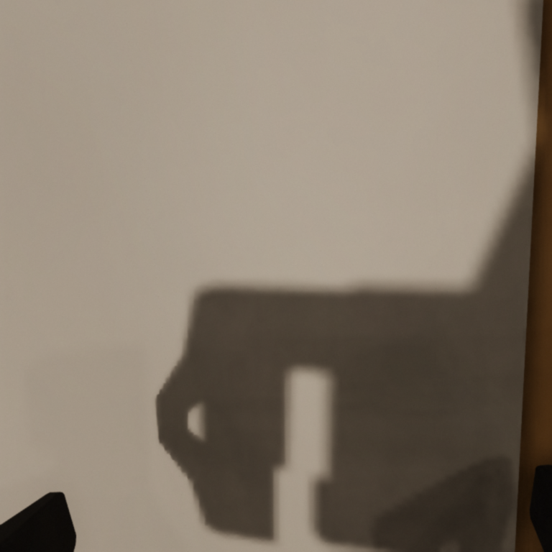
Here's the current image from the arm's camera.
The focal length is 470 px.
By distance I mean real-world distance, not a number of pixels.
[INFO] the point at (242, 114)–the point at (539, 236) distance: 69 millimeters.
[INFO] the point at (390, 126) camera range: 98 millimeters.
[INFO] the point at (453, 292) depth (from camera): 102 millimeters.
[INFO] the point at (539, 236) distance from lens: 99 millimeters.
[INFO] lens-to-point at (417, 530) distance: 117 millimeters.
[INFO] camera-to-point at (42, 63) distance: 115 millimeters.
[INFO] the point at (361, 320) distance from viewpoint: 109 millimeters.
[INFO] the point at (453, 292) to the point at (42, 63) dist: 111 millimeters.
